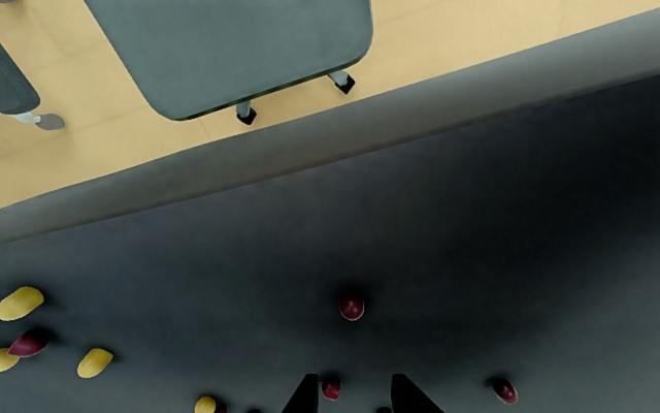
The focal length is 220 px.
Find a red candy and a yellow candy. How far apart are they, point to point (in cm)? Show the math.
Red candy: at (349, 306), depth ≈ 10.4 cm
Yellow candy: at (13, 309), depth ≈ 10.4 cm
Difference in the image plane ≈ 16.2 cm
Depth difference = 10.4 − 10.4 = 0.0 cm
Straight-line distance = √(difference in the image plane² + depth difference²) = √(16.2² + 0.0²) = 16.2 cm
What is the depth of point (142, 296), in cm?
11.5
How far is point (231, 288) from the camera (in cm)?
11.2
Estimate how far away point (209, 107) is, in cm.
41.8
